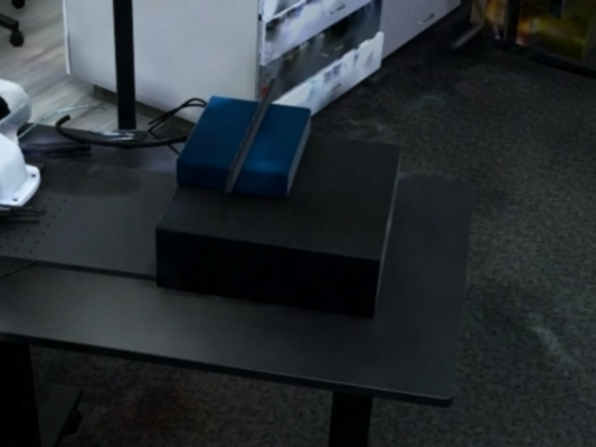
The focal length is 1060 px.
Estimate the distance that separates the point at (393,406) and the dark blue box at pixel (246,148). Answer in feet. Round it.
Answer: Approximately 3 feet.
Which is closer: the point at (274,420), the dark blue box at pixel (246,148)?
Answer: The dark blue box at pixel (246,148).
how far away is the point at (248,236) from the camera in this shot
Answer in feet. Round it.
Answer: Approximately 5 feet.
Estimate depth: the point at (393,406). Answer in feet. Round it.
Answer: Approximately 8 feet.
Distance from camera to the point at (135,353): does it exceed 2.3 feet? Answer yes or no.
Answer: Yes.
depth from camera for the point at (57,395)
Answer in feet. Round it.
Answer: Approximately 8 feet.
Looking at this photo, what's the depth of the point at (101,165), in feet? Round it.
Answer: Approximately 6 feet.
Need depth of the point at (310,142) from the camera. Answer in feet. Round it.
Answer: Approximately 6 feet.
